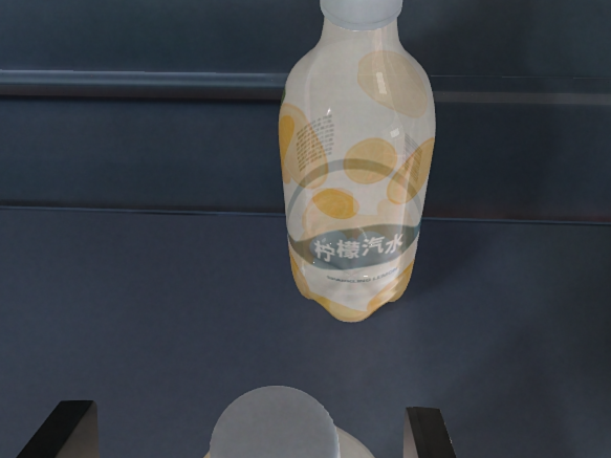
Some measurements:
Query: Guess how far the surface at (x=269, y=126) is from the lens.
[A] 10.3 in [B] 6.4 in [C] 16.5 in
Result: [C]
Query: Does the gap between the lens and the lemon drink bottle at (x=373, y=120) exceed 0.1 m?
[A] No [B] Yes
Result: [B]
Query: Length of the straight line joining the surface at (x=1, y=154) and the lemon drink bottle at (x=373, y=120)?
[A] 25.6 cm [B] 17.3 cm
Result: [A]
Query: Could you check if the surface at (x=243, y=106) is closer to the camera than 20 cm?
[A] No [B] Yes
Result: [A]
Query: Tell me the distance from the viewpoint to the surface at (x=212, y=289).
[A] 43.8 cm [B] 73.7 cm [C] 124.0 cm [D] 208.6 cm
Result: [A]
